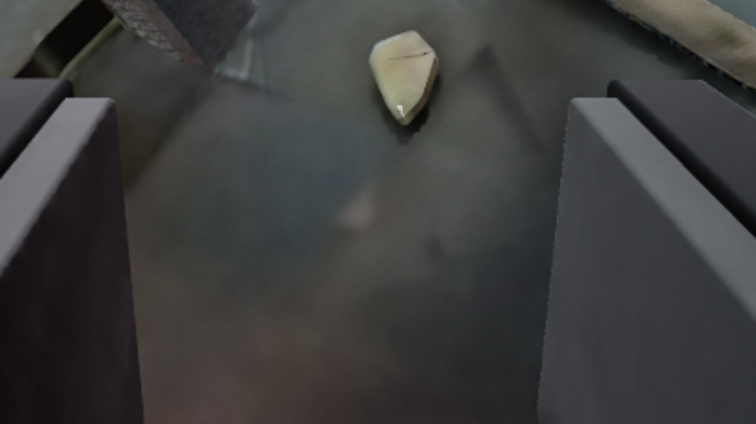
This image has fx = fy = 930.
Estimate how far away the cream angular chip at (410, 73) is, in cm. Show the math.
True size ≈ 1.6 cm
Endpoints: (380, 89), (438, 60)
Apparent size = √((438 - 380)² + (89 - 60)²) = 65 px
Distance = focal length × true size / apparent size = 930 × 1.6 / 65 = 22.9 cm
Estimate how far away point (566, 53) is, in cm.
22.7
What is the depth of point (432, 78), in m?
0.233
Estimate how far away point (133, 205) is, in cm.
25.3
